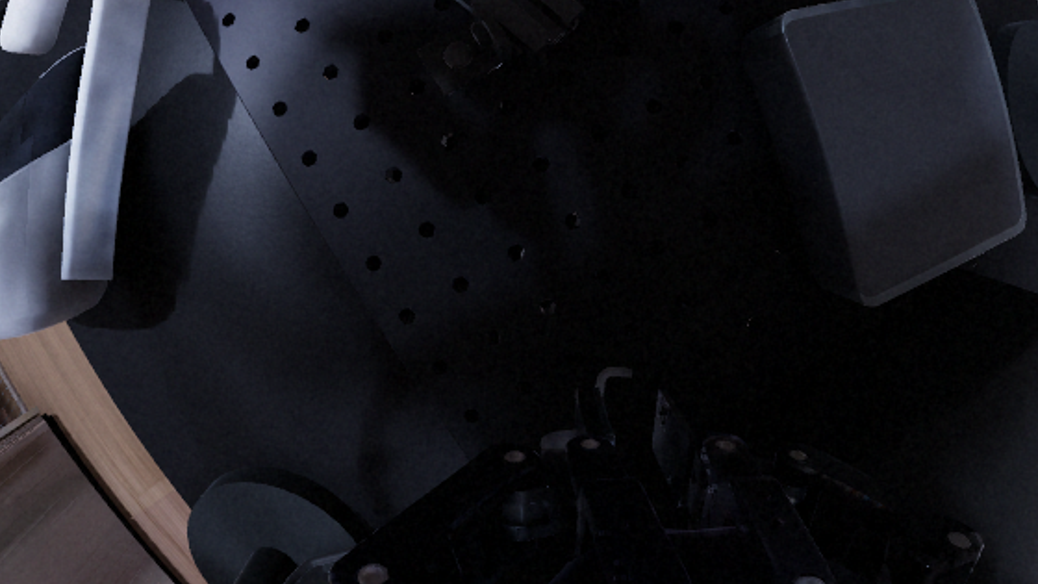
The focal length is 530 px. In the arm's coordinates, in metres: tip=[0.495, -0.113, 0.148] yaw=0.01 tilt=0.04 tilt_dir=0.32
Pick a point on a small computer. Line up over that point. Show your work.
Small computer: pixel (885, 143)
Going straight down, the gripper lands at: (599, 364)
Offset right in the picture: about 0.101 m
Offset up in the picture: about 0.100 m
Picture right, in the arm's axes = (cos(yaw), sin(yaw)) = (cos(0.01), sin(0.01)) = (1.000, 0.010)
Picture up, in the arm's axes = (-sin(yaw), cos(yaw)) = (-0.010, 1.000)
Move = offset right * picture right + offset up * picture up = 0.101 * (1.000, 0.010) + 0.100 * (-0.010, 1.000) = (0.100, 0.101) m
Target = tip + move = (0.495, -0.113) + (0.100, 0.101) = (0.595, -0.012) m
Distance to move = sqrt(0.100^2 + 0.101^2) = 0.142 m
Lined up before moving (within 0.02 m)? 0.142 >= 0.02, so no
